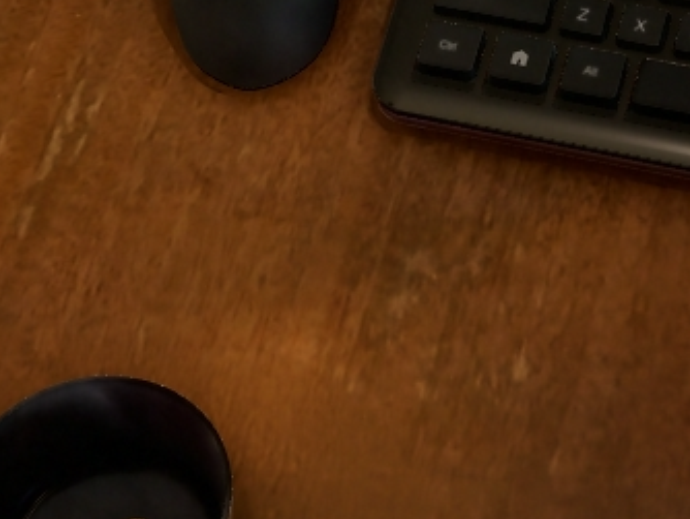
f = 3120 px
| depth at the black computer mouse @ <242, 17> (millimeters) | 1021 |
| the spot at <577, 25> depth (millimeters) | 1013 |
| measured distance the spot at <141, 300> to the spot at <46, 404> (millimeters) | 69 |
| the spot at <242, 406> z distance from camera (millimeters) | 974 |
| the spot at <189, 333> depth (from camera) (millimeters) | 989 |
| the spot at <46, 404> distance from viewpoint (millimeters) | 941 |
